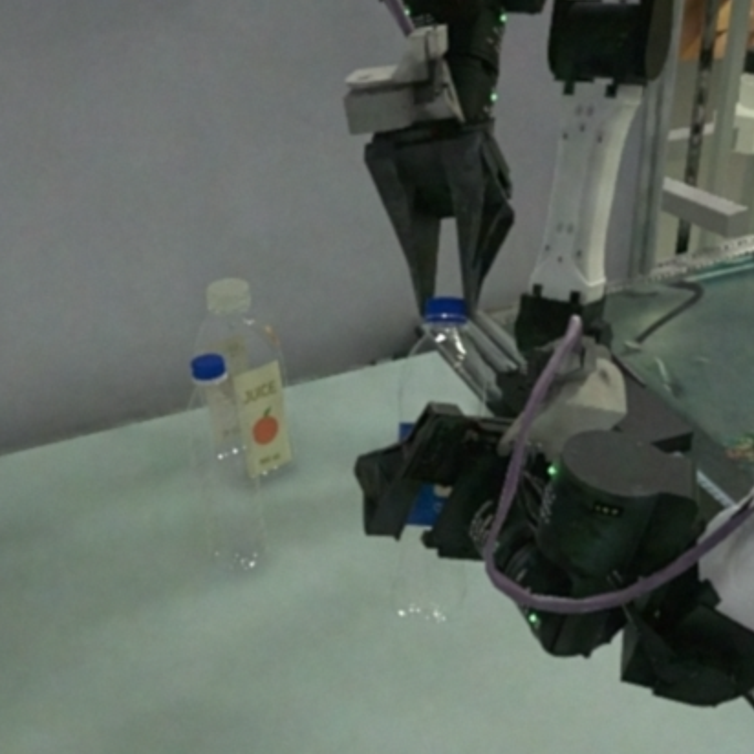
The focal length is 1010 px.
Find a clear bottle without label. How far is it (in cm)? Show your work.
Location: (227, 476)
Endpoints: (194, 479), (257, 469)
Size in the image = √((257 - 194)² + (479 - 469)²) = 64 px
Actual size ≈ 5.9 cm
Distance = focal length × actual size / size in the image = 1010 × 5.9 / 64 = 93.1 cm
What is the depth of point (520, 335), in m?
1.012
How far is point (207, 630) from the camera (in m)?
0.926
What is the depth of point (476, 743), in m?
0.785
